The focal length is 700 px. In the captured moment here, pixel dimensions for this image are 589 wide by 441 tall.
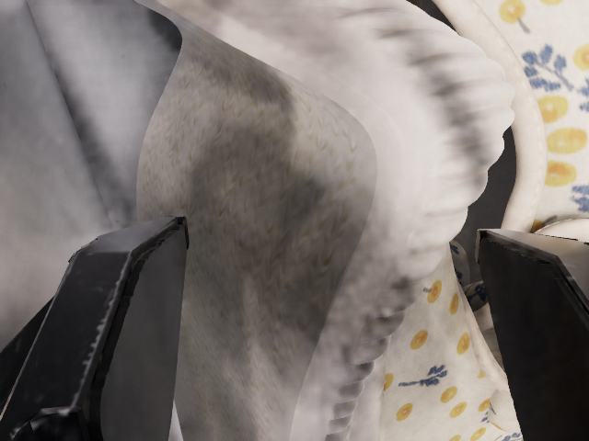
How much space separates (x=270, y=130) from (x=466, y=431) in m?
0.082

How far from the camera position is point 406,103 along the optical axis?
0.298ft

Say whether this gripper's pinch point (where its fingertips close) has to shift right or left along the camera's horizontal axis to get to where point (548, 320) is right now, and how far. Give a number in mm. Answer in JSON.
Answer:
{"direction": "right", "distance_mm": 21}

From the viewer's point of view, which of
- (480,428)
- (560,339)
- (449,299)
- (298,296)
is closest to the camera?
(560,339)

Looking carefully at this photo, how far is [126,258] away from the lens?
0.263 ft

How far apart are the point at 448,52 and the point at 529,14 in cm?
3.0

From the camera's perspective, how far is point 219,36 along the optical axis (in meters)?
0.093

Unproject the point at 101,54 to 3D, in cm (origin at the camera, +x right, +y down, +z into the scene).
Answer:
(-4.2, -3.6, 15.3)

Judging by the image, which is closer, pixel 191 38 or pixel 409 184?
pixel 409 184

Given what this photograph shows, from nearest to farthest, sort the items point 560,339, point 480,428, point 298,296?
point 560,339 < point 298,296 < point 480,428

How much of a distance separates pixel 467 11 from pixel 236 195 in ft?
0.163

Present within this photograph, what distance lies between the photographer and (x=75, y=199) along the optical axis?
0.145 metres

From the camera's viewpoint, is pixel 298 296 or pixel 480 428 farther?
pixel 480 428

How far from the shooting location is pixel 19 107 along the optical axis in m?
0.121

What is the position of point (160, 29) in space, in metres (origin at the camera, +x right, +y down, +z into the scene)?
(-0.029, -0.042, 0.153)

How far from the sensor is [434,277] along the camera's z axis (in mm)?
120

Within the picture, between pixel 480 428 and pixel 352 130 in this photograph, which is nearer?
pixel 352 130

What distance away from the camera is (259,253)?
112mm

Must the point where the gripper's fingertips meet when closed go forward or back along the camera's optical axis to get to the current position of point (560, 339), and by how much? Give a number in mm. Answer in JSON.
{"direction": "back", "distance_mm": 34}

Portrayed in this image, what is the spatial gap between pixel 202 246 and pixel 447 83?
0.058 m

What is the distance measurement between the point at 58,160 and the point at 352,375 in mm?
75

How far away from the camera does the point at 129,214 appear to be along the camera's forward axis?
0.578 ft

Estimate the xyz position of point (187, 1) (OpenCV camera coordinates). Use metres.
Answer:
(-0.015, -0.030, 0.096)

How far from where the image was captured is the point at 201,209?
0.130 metres

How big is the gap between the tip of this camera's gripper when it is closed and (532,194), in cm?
3.7

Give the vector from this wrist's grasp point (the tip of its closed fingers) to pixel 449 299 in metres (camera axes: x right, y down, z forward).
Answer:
(0.020, 0.013, 0.016)

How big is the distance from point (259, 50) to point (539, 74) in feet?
0.170
